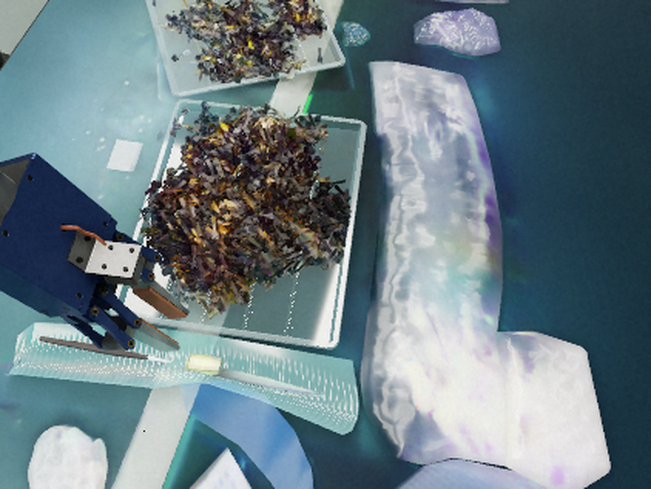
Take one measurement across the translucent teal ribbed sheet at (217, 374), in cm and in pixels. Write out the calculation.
Real span ~ 36.4 cm
Opposite edges: (17, 339), (357, 399)
Span in the image = sqrt((357 - 17)**2 + (399 - 339)**2) = 345 px
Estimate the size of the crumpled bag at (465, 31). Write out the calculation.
Real span ~ 12.2 cm
Opposite edges: (411, 31), (496, 31)
Span in the image = 496 - 411 = 85 px
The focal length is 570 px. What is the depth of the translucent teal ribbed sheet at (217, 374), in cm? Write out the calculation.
Depth = focal length * real span / span in the image = 570 * 36.4 / 345 = 60.1 cm
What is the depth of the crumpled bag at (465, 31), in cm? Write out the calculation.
Depth = focal length * real span / span in the image = 570 * 12.2 / 85 = 81.8 cm
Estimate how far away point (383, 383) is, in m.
0.593
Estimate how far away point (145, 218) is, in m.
0.660
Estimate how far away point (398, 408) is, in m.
0.583
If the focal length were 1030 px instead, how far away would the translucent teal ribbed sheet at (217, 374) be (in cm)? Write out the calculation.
Depth = focal length * real span / span in the image = 1030 * 36.4 / 345 = 108.7 cm
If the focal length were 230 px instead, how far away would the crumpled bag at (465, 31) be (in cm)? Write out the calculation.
Depth = focal length * real span / span in the image = 230 * 12.2 / 85 = 33.0 cm
